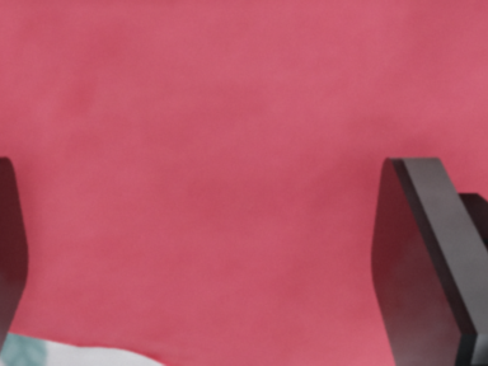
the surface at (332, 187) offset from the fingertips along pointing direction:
2.3 centimetres
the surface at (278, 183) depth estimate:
12.9 centimetres
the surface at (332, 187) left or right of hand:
right
